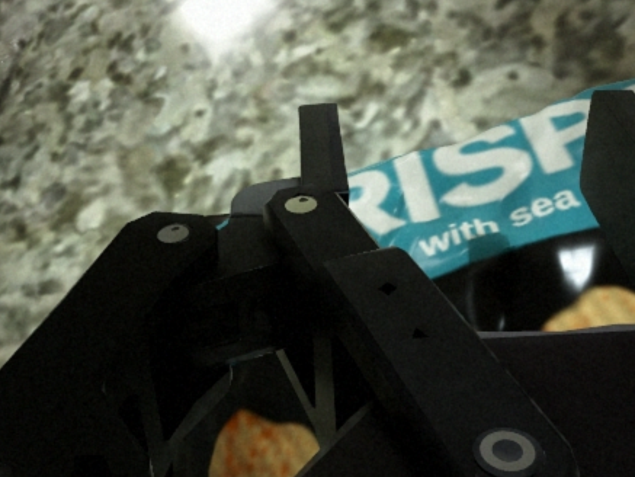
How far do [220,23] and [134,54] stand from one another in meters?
0.04

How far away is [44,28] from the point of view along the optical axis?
15.47 inches

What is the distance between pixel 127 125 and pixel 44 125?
0.135ft

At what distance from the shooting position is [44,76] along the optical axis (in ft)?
1.24

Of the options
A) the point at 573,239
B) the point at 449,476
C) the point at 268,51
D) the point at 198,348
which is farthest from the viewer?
the point at 268,51

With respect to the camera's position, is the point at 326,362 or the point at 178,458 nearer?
the point at 326,362

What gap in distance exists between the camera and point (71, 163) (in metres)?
0.34

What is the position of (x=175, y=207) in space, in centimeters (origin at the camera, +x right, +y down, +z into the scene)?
(-5.3, -1.2, 31.8)

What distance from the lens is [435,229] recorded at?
232mm

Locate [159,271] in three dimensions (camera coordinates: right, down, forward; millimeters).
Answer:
(-21, 4, 111)

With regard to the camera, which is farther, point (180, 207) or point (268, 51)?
point (268, 51)

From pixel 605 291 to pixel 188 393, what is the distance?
0.408 feet

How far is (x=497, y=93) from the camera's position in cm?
29.9

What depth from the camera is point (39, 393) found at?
91 millimetres

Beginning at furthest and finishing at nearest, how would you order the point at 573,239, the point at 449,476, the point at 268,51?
the point at 268,51, the point at 573,239, the point at 449,476

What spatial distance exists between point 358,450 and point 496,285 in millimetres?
137

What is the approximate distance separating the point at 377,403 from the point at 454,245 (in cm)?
13.5

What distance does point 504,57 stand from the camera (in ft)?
1.00

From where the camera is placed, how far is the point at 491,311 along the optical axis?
0.715 feet

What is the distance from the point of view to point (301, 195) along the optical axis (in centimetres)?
12.7

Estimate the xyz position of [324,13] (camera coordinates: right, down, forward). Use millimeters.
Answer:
(3, -90, 343)

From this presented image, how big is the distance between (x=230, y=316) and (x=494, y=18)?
226mm

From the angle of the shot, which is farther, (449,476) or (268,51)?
(268,51)
